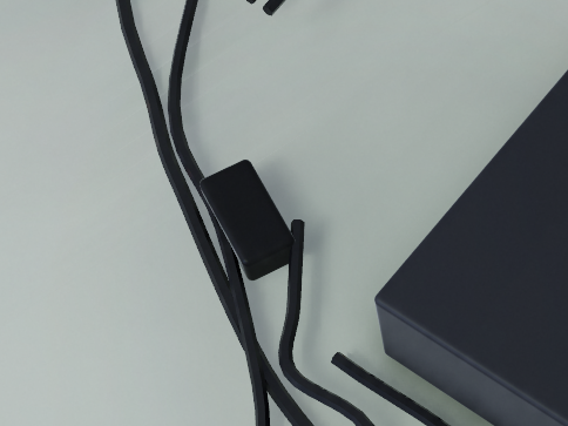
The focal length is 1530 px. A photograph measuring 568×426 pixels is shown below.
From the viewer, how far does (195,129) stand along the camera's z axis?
2.342 feet

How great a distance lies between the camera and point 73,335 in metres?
0.67

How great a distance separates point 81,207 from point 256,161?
8.1cm

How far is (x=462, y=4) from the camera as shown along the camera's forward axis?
0.73 m

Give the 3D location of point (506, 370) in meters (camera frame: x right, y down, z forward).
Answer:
(0.084, 0.059, 0.573)

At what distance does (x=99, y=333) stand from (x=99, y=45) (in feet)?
0.51

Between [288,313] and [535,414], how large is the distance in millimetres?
121

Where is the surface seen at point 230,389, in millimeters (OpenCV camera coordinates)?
(-22, 74, 642)

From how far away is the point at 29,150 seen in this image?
0.72 m

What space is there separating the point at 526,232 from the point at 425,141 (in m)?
0.10

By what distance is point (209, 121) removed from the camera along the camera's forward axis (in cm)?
71.5

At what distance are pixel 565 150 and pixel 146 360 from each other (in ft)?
0.65

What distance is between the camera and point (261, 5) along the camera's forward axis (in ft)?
2.45

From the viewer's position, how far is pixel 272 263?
661 millimetres

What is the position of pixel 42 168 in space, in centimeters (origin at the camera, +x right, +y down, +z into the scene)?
(-11.0, -2.0, 71.4)

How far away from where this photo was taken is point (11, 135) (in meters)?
0.73

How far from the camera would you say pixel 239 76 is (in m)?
0.73
